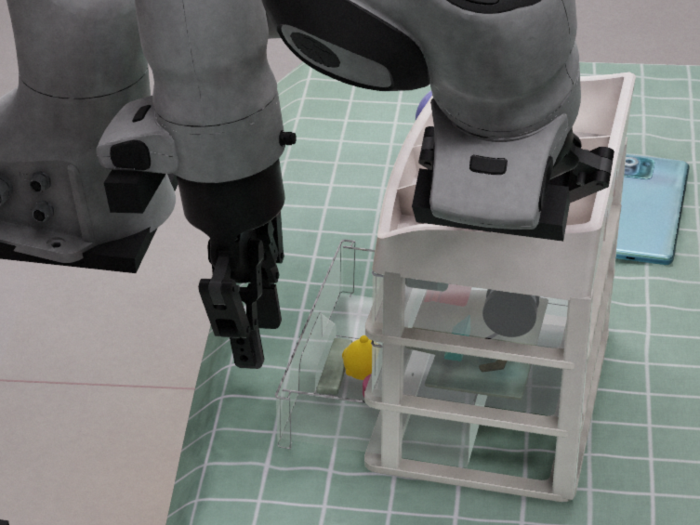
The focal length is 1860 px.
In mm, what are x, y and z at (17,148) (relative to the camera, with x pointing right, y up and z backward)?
(-284, 98, -1583)

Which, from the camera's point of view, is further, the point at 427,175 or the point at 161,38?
the point at 161,38

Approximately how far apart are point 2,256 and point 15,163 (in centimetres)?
8.7

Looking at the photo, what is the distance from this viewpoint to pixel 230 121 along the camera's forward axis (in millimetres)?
1270

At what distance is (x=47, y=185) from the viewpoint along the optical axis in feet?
5.199

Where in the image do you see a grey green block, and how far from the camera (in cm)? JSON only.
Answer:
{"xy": [335, 361], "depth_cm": 147.1}

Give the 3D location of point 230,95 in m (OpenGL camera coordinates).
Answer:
(-0.082, 0.114, -1.264)

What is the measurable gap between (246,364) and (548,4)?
20.16 inches

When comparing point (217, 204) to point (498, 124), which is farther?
point (217, 204)

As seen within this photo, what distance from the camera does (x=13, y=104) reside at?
5.228 ft

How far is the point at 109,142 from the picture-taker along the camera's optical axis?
131.2 centimetres

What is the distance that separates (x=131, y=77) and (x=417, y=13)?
0.621 meters

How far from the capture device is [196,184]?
51.56 inches

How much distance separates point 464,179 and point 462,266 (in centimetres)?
19.1

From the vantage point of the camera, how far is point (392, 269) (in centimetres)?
127.5

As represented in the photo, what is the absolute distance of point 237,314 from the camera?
1.335 metres

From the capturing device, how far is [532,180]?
1.069 metres

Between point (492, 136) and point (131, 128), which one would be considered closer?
point (492, 136)
